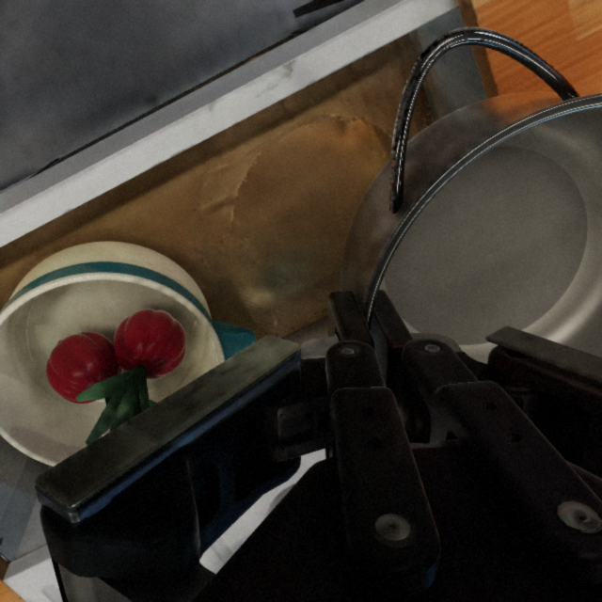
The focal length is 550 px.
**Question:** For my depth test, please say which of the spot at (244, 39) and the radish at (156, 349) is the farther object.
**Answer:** spot at (244, 39)

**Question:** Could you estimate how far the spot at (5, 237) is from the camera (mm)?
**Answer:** 234

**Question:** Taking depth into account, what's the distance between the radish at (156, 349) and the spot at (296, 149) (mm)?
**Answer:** 137

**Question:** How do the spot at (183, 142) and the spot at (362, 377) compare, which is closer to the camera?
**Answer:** spot at (362, 377)

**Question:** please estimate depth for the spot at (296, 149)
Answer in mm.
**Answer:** 310

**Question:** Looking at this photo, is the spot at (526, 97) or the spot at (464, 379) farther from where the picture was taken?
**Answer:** spot at (526, 97)

